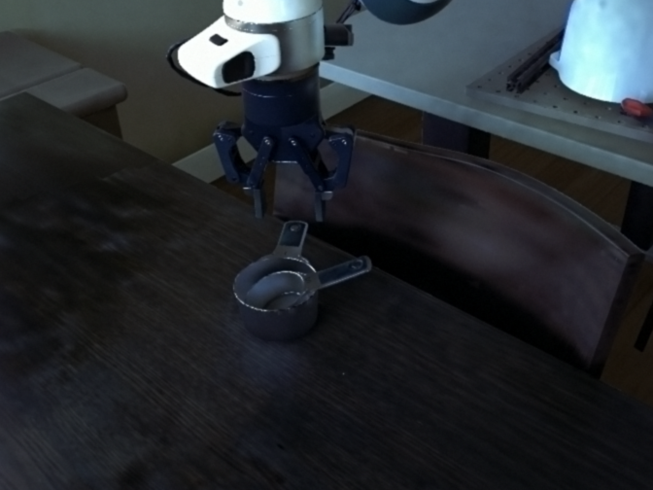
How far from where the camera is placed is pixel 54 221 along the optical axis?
3.109ft

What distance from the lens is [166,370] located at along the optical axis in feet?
2.37

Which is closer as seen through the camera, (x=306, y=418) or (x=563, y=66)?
(x=306, y=418)

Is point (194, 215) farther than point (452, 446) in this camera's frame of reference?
Yes

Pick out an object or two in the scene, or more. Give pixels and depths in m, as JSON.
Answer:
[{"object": "silver container", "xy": [261, 322], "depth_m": 0.731}]

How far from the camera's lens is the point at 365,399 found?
0.68m

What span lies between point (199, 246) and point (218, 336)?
164 mm

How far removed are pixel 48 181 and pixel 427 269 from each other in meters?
0.54

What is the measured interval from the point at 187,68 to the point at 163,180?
1.260 feet

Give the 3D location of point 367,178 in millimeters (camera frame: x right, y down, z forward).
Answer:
(49, -78, 877)

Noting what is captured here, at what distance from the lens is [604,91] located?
0.86 m

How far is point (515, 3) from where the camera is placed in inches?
47.67

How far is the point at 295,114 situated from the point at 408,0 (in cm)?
16.3

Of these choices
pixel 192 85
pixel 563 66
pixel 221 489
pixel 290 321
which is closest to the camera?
pixel 221 489

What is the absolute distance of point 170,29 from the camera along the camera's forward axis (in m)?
2.16

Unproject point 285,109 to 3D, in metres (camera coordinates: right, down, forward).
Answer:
(-0.038, -0.124, 0.683)

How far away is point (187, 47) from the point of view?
0.66 m

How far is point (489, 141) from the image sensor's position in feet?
3.47
